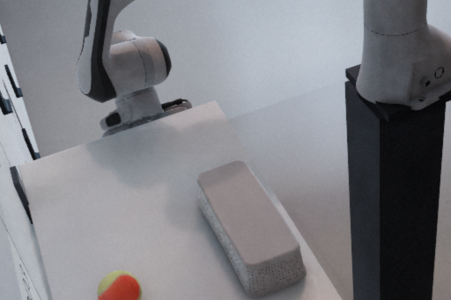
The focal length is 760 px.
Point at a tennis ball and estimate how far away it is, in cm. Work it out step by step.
Position in the image: (121, 294)
Opposite edges: (97, 292), (141, 292)
Size in pixels = 141 - 97 = 44 px
Physical size: about 6.5 cm
Depth = focal length * physical size / size in pixels = 760 * 6.5 / 44 = 112.3 cm
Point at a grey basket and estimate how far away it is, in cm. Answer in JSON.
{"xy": [236, 229], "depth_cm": 115.1}
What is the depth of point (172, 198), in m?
1.315
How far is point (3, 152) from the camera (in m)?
1.336
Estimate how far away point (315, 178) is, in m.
2.427
